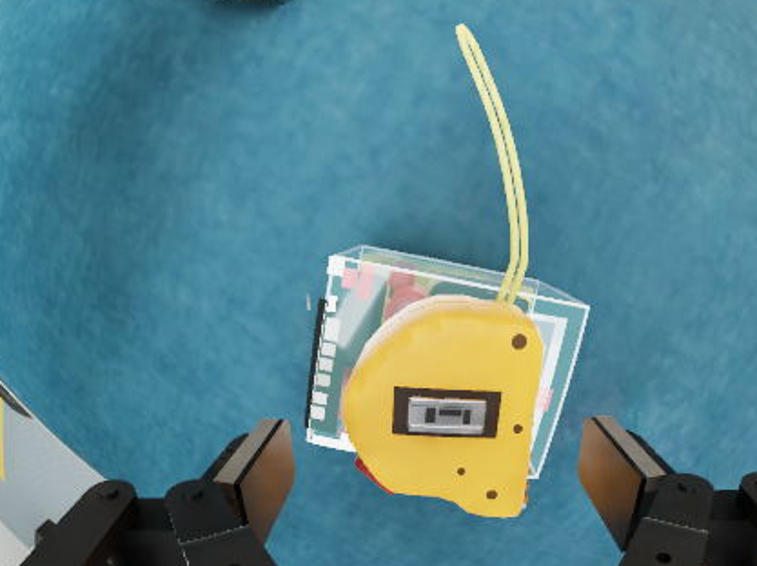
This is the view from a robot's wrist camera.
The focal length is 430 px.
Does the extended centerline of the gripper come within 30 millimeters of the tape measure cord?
no

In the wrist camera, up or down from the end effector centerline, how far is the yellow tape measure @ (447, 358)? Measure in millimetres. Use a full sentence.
The vertical component of the yellow tape measure @ (447, 358)'s offset from the gripper axis, in the wrist image, is 24 millimeters up.

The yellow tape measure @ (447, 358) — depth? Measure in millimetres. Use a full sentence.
The range from the camera to the yellow tape measure @ (447, 358) is 129 millimeters.

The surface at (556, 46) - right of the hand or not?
yes

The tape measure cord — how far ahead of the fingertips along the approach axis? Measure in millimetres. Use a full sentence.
The axial distance from the jaws to the tape measure cord is 42 millimeters.

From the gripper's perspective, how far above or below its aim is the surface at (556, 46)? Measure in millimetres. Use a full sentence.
For the arm to point straight at the surface at (556, 46), its up/down shift in the gripper's own frame is 181 millimeters up.

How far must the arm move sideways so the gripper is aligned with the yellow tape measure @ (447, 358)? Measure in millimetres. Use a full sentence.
To be in line with the yellow tape measure @ (447, 358), the fingertips should slide 3 millimeters to the right.

